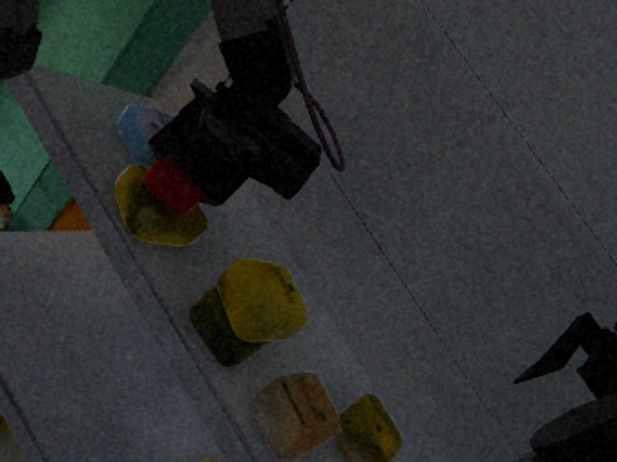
Q1. What's the camera depth reading for the tissue pack seen at (298, 428)?
Options: 55 centimeters | 29 centimeters
A1. 55 centimeters

Q2. What width must the gripper clear to close on the tissue pack seen at (298, 428)?
Options: 11 centimeters | 5 centimeters
A2. 11 centimeters

